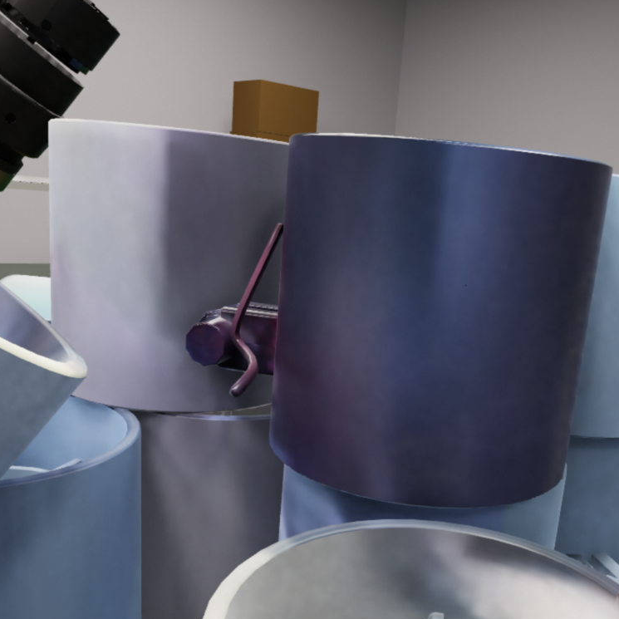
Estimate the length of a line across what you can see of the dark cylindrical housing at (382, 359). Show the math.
Actual span ≈ 5.5 cm
Edge pixels: (360, 496), (418, 138)
Span in the image = sqrt((418 - 360)^2 + (496 - 138)^2) = 363 px
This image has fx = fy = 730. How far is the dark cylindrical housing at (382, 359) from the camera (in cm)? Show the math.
Depth = focal length * actual span / span in the image = 730 * 5.5 / 363 = 11.1 cm
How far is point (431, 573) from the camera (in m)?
0.11
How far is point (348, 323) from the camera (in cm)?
11.1
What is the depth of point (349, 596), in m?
0.11
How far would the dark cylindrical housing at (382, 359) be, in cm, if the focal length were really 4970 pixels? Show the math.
Depth = focal length * actual span / span in the image = 4970 * 5.5 / 363 = 75.3 cm
